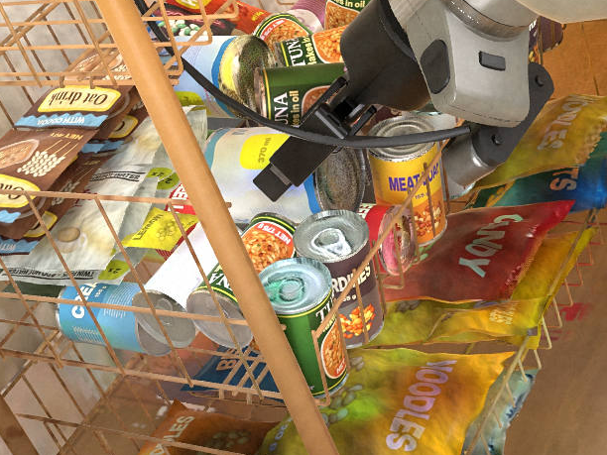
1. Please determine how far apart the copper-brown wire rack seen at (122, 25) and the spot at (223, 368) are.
About 63.7 cm
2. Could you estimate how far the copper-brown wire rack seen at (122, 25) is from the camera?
About 74.1 cm
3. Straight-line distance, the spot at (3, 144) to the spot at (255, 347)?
About 28.1 cm
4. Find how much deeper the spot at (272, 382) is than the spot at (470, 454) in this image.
About 18.4 cm
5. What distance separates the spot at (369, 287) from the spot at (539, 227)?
About 35.8 cm
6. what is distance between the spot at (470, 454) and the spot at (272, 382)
About 25.2 cm
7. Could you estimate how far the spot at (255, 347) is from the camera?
About 98.7 cm
